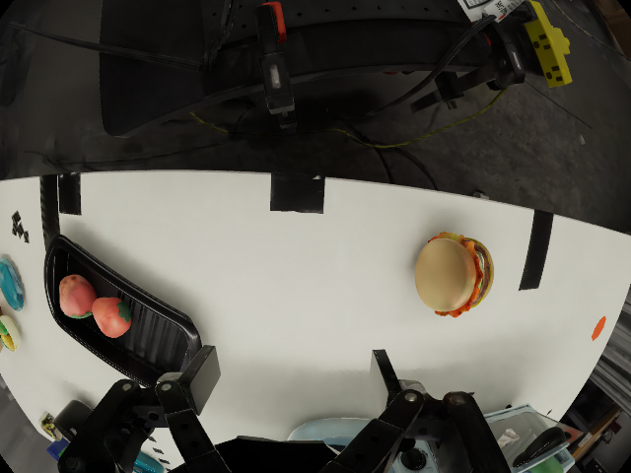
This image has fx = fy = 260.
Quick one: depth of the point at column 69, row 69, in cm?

76.0cm

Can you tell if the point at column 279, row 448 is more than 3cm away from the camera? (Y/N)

Y

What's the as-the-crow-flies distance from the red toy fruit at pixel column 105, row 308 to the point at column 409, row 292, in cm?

34.2cm

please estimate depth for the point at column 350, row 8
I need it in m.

0.178m

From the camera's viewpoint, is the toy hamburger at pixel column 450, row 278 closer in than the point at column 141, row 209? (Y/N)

Y

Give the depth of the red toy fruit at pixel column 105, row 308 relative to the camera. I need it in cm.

22.5cm

